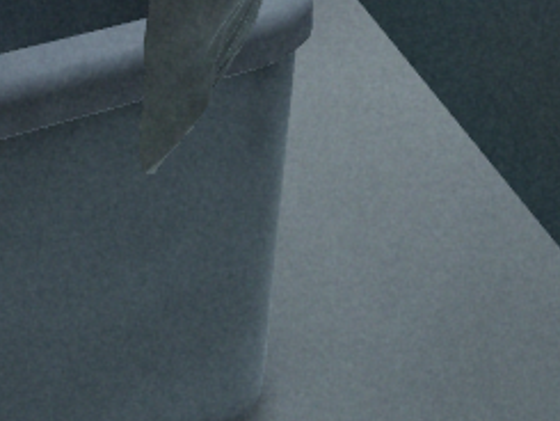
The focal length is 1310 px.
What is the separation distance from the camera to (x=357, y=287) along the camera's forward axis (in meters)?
0.830

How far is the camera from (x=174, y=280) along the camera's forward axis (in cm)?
63.1

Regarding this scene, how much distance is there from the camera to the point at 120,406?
2.311 feet

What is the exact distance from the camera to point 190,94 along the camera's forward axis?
40.6 cm

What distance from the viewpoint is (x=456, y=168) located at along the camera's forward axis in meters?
0.888

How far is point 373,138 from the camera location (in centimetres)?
90.5

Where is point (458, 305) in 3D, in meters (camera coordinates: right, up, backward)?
(0.112, -0.059, -0.821)

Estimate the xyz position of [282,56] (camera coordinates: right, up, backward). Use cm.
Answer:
(0.1, 6.2, -52.5)

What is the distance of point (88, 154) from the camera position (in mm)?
537

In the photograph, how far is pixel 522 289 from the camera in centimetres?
82.8

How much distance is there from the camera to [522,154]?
1.880 meters
